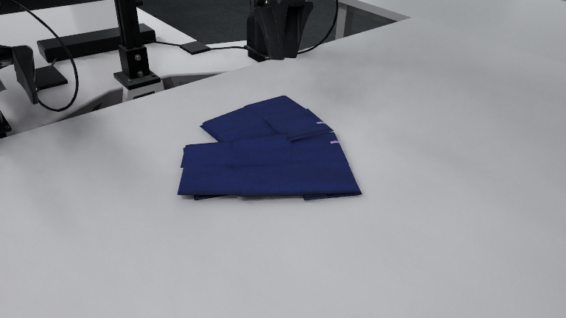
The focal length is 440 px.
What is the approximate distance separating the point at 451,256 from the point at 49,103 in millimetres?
735

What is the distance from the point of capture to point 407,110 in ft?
2.664

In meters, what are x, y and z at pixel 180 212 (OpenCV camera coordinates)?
(-0.133, 0.069, 0.568)

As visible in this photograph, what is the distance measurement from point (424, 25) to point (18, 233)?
1092mm

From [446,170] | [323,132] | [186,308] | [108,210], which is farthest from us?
[323,132]

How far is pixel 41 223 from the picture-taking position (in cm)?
54.4

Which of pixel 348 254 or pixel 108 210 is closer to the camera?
pixel 348 254

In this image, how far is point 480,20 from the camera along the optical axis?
129.5 centimetres

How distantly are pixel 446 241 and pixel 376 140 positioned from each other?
233mm

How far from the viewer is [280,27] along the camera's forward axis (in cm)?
55.4

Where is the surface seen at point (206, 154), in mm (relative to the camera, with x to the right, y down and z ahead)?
(-112, -6, 647)

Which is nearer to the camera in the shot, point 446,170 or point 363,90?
point 446,170

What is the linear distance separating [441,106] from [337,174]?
325 millimetres

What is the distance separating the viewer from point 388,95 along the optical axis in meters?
0.861

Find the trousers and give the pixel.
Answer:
(314,168)

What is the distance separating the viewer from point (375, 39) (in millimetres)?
1114

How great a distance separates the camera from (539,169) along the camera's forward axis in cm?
67.2

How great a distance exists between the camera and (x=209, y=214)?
567 mm
